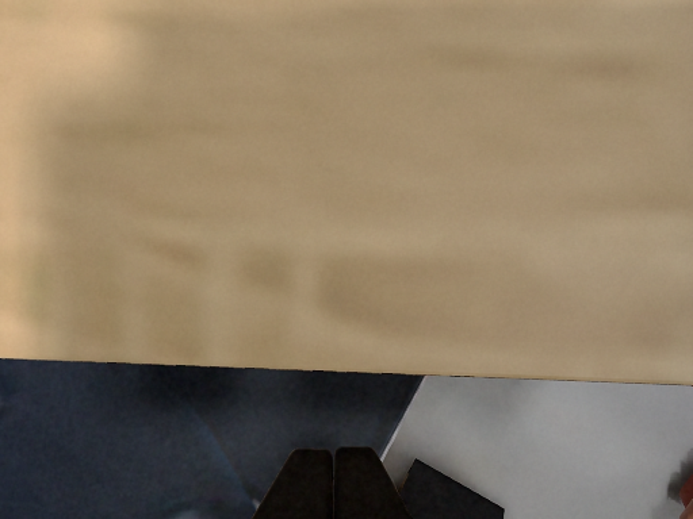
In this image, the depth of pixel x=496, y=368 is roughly 71 mm.
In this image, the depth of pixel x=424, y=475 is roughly 1128 mm.
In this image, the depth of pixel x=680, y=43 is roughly 66 mm.
